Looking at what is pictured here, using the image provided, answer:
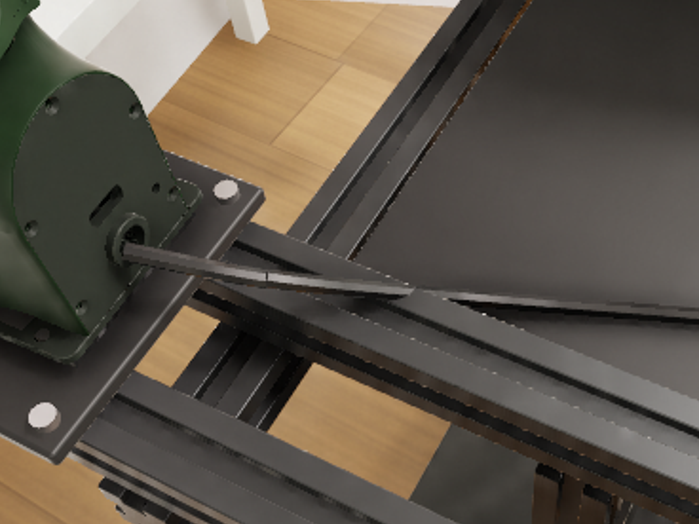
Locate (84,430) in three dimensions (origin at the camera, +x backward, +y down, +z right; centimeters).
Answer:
(-34.0, 5.5, -8.6)

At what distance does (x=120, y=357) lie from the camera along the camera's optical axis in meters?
0.349

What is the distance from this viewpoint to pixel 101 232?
0.330 meters

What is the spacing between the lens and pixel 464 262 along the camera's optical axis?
0.394 meters

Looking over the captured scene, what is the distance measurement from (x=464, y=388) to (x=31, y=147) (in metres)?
0.152

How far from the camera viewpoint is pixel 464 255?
397 millimetres

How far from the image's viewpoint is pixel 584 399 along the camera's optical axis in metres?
0.332

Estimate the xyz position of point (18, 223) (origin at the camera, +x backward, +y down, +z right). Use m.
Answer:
(-0.296, -0.011, -0.093)

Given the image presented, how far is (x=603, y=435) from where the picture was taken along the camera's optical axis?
318 mm

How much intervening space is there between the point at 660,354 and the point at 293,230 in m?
0.156

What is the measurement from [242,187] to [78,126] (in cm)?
9.2

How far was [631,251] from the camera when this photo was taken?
0.388 m

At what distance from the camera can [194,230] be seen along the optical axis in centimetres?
37.8

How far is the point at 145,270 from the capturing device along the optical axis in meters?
0.357

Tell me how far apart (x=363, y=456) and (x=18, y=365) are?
34.32 inches

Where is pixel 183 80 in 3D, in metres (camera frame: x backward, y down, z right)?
(-1.612, -0.281, -0.256)

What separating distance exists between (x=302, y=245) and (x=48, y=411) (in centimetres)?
10.5

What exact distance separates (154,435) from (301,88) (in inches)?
49.90
